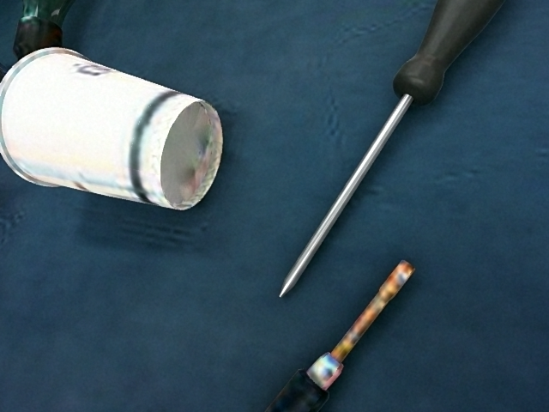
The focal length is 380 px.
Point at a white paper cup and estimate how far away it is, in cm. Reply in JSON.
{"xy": [94, 136], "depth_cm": 16.2}
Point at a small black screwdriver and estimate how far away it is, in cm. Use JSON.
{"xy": [315, 384], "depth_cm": 13.7}
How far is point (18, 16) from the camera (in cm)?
34.4
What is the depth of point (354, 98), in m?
0.193
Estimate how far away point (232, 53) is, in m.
0.235
